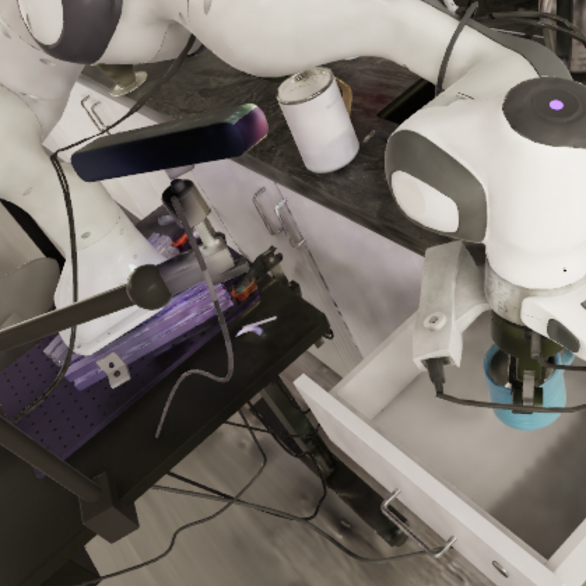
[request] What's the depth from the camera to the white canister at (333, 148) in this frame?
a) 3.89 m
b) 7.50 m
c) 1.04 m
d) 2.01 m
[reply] c
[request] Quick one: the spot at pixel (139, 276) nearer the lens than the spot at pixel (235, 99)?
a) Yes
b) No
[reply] a
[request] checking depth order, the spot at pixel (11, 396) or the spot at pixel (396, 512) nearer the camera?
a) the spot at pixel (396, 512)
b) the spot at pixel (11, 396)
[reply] b
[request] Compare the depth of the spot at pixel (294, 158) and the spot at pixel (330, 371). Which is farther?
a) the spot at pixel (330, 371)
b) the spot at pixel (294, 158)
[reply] a
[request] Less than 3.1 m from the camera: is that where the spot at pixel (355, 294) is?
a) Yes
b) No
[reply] a
